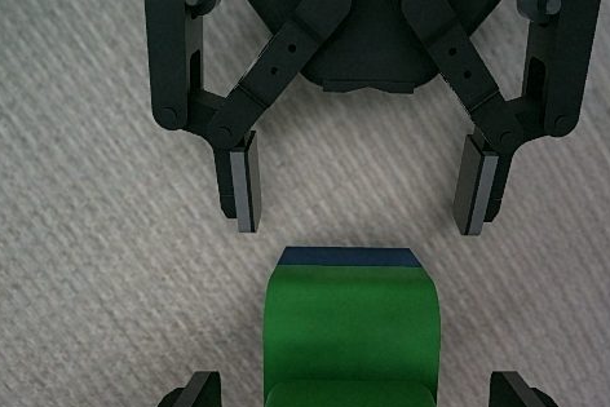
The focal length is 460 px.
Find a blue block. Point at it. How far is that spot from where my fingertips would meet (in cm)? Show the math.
Where the fingertips would meet: pixel (354, 388), depth ≈ 15.2 cm
Blue block: pixel (396, 259), depth ≈ 20.8 cm
Ahead = object depth - fingertip depth = 20.8 - 15.2 = 5.6 cm
Right of the fingertips ≈ 2.1 cm
Down from the fingertips ≈ -4.0 cm
Distance = √(ahead² + right² + down²) = √(5.6² + 2.1² + (-4.0)²) = 7.2 cm
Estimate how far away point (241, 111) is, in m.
0.158
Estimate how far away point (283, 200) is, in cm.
22.7
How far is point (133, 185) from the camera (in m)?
0.226
